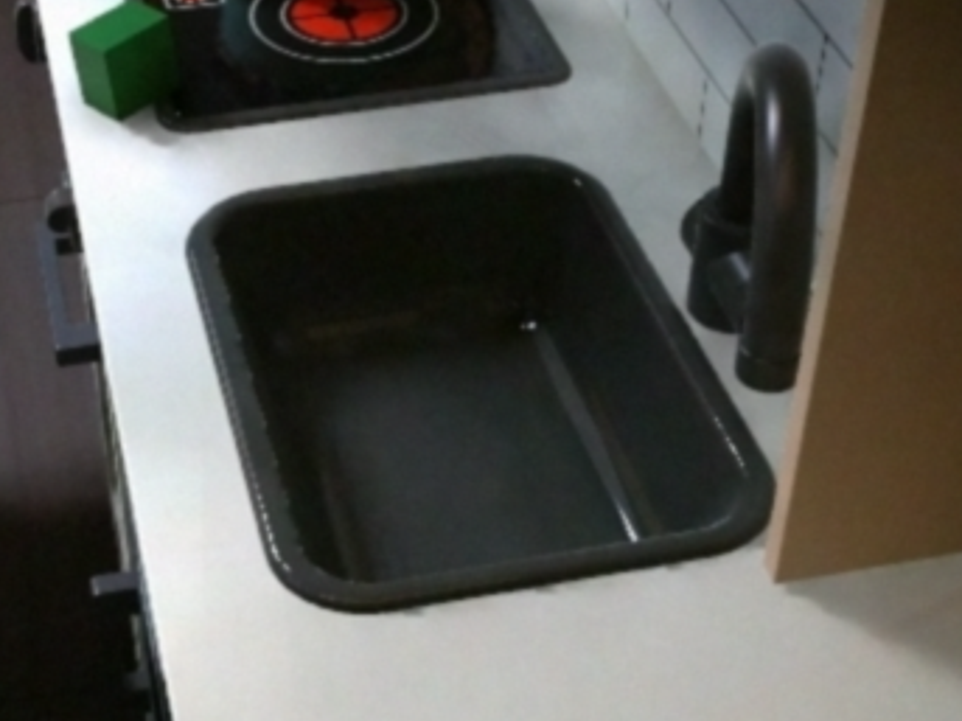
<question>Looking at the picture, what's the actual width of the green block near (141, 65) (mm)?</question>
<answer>47</answer>
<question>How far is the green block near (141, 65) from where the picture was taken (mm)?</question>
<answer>848</answer>
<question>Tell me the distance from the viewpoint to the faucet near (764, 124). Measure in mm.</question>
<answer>597</answer>
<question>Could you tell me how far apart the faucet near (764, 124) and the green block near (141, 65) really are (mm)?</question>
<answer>335</answer>
